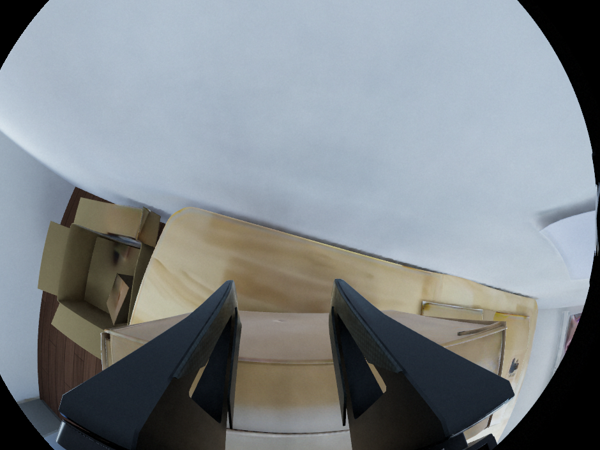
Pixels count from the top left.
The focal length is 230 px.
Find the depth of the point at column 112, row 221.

719 millimeters.

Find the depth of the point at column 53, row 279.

588 millimeters.

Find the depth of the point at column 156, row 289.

436 millimeters.

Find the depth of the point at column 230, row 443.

102 millimeters.

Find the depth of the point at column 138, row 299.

424 millimeters.

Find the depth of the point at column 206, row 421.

45 millimeters.

